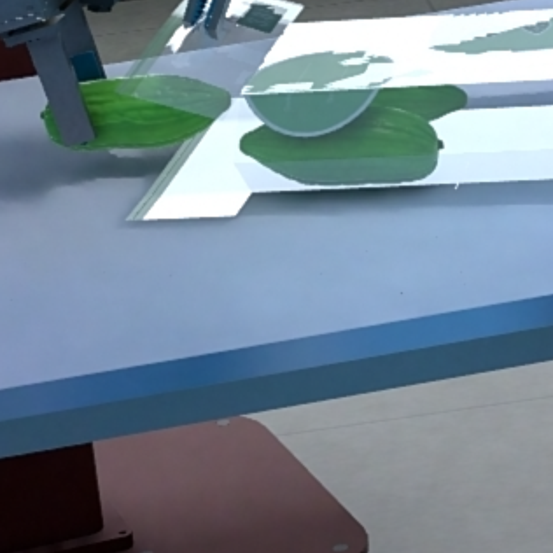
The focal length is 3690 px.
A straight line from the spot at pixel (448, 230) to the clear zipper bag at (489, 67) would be 0.14 metres long.
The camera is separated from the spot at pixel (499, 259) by 2.22 metres.
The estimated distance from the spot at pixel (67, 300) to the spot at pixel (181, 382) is 0.14 metres.
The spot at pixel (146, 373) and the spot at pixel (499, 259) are 0.24 metres apart.
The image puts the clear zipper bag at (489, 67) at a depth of 2.38 metres.
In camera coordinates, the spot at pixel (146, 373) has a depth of 2.12 metres.
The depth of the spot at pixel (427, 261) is 2.24 metres.
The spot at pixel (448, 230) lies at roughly 2.29 metres from the camera.
